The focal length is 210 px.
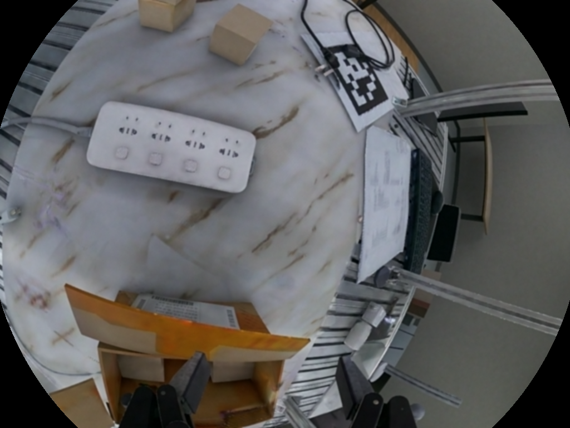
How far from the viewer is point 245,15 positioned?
177 millimetres

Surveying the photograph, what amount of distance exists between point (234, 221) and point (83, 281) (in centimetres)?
24.1

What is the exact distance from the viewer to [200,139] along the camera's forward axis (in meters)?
0.21

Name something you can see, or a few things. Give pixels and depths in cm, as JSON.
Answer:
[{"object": "block", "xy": [242, 29], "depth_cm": 18.0}, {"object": "printed paper sheet", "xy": [384, 189], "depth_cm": 40.8}, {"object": "white power strip", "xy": [152, 154], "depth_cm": 18.5}, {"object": "black power cord", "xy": [349, 52], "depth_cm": 31.8}, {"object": "black keyboard", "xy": [418, 155], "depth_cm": 45.0}]

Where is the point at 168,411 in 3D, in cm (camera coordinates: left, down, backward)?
(4.9, 8.3, -4.7)

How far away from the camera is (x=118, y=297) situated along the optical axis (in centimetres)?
18.2

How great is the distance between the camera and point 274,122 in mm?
280

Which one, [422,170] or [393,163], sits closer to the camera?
[393,163]

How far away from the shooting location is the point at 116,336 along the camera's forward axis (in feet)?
0.32

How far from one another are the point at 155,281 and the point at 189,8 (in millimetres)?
395

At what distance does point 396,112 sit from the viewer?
16.78 inches

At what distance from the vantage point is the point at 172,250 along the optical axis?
233 millimetres

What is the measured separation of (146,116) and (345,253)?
1.257 feet

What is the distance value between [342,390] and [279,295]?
0.24m

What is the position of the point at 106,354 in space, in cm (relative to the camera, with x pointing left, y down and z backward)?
(17.0, 13.4, -10.8)

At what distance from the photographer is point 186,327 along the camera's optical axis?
0.370 feet

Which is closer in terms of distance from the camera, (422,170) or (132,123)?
(132,123)

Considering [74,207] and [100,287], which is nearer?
[74,207]
